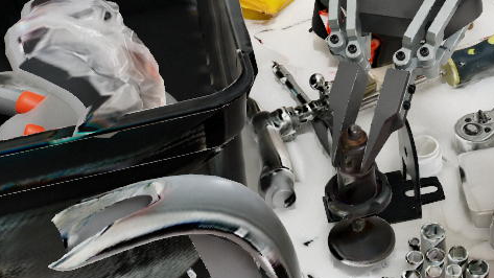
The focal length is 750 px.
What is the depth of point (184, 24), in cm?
73.8
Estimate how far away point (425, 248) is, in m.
0.450
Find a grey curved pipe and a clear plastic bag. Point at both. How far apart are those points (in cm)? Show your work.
Grey curved pipe: pixel (216, 219), depth ≈ 37.0 cm
Clear plastic bag: pixel (57, 27), depth ≈ 36.6 cm
Difference in the image plane ≈ 12.2 cm
Depth difference = 37.0 − 36.6 = 0.4 cm
Straight-line distance = √(difference in the image plane² + depth difference²) = √(12.2² + 0.4²) = 12.2 cm
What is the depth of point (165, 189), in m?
0.366
